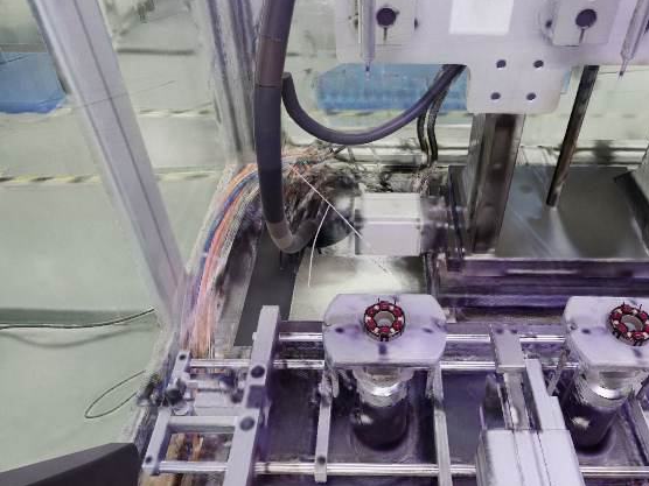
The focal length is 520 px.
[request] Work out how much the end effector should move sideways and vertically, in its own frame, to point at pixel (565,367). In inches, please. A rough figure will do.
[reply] right: 6, then down: 3
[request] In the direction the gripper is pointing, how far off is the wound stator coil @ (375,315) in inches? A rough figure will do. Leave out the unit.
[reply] 10
